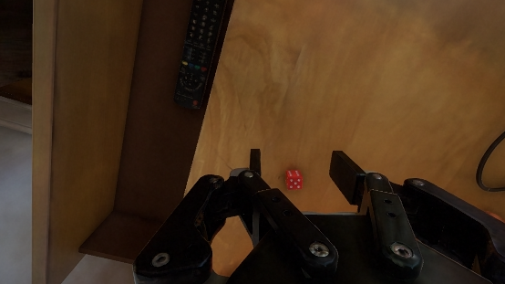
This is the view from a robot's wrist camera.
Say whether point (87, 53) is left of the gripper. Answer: yes
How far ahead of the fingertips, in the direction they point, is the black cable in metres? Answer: ~0.022 meters
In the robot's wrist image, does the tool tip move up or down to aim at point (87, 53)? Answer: up
